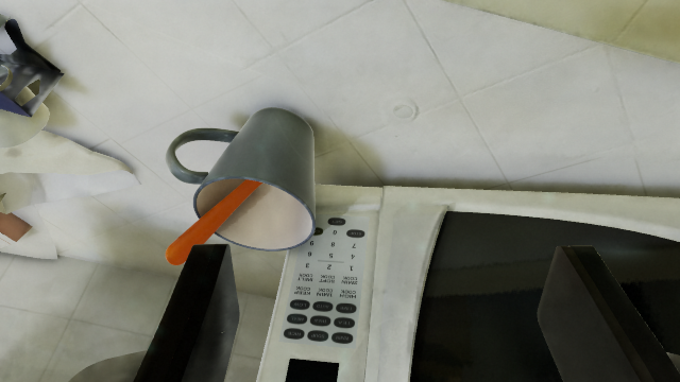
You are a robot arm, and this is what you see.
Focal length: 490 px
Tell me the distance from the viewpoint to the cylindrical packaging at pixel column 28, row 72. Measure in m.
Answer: 0.433 meters
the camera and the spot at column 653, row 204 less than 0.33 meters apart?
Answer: no
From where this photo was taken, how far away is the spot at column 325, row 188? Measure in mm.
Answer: 472 millimeters
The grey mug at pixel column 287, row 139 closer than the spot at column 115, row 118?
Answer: yes
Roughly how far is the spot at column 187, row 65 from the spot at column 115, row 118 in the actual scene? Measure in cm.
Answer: 11.4 centimeters
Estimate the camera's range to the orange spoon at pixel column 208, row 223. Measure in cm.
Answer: 40.7 centimeters
